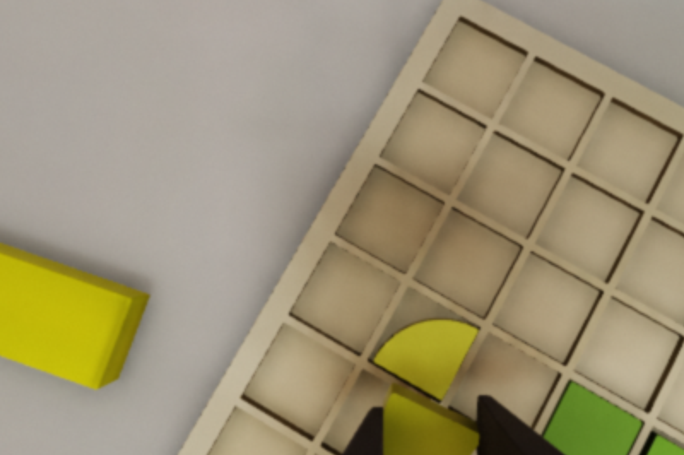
1. Alignment to the yellow block, two components please: lateral and vertical.
(1) 10.9 centimetres to the right / 0.8 centimetres up (2) 10.9 centimetres to the left / 0.8 centimetres up
2
2. How far do the fingertips need to slide left or right to match up with the yellow quarter round tile near 436,366, in cm?
0.5 centimetres to the right
3. If we only count the gripper's forward direction, how far is the yellow block from the fingertips?
(1) 2.7 centimetres (2) 5.9 centimetres
1
